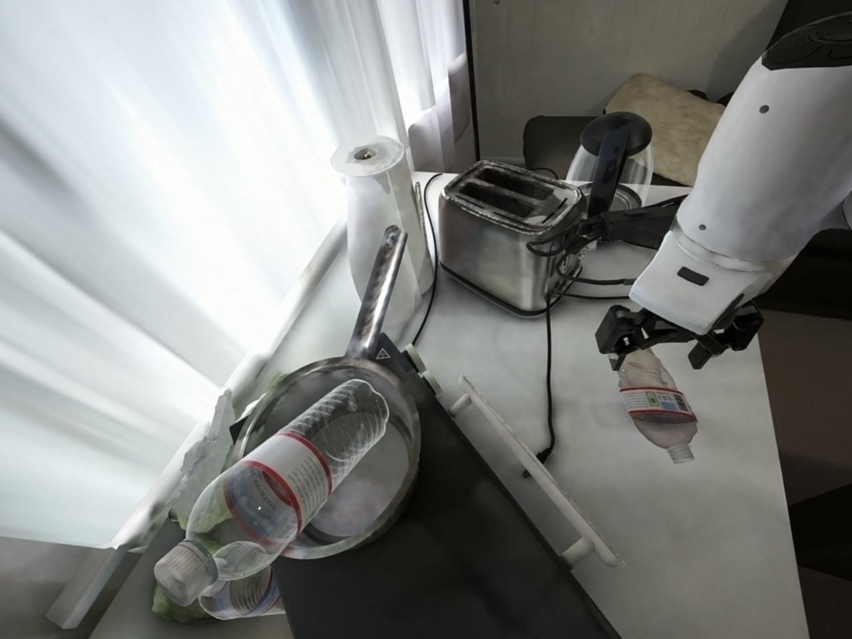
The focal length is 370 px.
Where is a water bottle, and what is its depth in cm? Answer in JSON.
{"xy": [285, 483], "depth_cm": 23.1}
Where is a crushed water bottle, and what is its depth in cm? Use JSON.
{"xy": [653, 412], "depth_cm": 49.5}
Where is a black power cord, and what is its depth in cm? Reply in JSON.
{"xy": [544, 454], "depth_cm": 51.5}
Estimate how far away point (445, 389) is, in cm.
61.3
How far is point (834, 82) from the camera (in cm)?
19.4
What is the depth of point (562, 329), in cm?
64.6
